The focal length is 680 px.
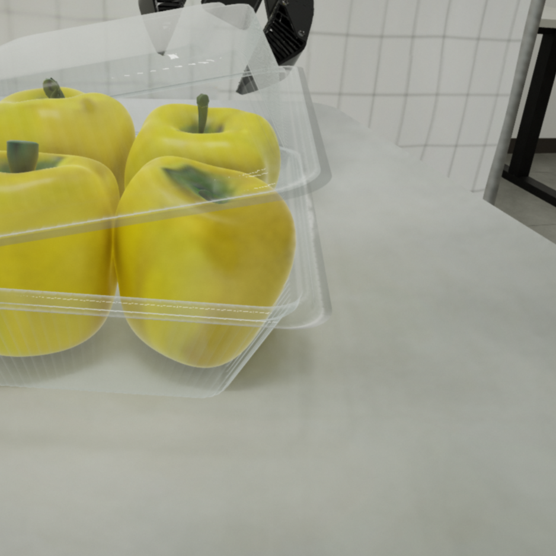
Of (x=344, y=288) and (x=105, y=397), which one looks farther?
(x=344, y=288)

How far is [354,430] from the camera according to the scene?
266 mm

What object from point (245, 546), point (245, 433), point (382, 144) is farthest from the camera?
point (382, 144)

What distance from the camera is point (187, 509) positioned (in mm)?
222

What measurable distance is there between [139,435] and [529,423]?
157mm

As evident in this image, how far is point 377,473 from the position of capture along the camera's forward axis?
9.66 inches

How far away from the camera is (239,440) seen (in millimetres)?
255

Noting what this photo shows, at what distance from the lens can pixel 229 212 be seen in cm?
25.9

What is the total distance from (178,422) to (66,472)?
4.6 cm

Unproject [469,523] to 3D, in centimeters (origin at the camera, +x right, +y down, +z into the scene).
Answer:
(6.4, 8.2, 22.8)

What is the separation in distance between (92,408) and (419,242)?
0.251 meters

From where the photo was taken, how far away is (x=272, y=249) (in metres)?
0.262

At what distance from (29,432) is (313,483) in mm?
105

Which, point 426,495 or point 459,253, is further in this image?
point 459,253

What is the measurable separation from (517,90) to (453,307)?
68.7 centimetres

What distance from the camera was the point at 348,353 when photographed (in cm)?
31.5

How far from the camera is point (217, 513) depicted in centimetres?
22.2

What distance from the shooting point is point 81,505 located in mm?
220

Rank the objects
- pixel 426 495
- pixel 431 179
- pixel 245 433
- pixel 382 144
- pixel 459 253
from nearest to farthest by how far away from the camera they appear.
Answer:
pixel 426 495 < pixel 245 433 < pixel 459 253 < pixel 431 179 < pixel 382 144

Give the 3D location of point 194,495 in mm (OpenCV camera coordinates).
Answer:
(-28, 73, 228)

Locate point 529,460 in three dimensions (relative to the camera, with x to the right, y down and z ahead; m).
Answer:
(0.096, 0.070, 0.259)

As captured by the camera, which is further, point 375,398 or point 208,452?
point 375,398
